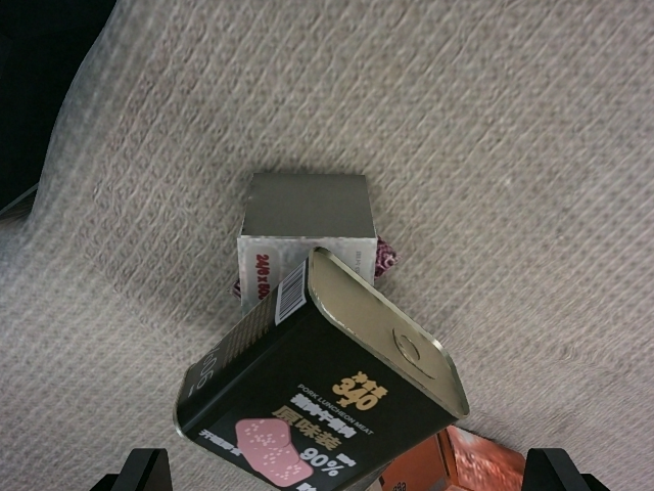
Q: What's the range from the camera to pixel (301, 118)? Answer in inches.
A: 9.7 inches from the camera.
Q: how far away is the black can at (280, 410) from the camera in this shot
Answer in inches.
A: 7.8 inches from the camera.
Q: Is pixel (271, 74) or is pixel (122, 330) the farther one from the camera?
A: Pixel (122, 330) is the more distant one.
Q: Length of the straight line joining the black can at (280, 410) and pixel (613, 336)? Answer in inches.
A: About 9.5 inches apart.
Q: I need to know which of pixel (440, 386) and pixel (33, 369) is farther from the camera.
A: My answer is pixel (33, 369).
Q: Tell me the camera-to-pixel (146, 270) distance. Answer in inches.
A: Around 11.4 inches.
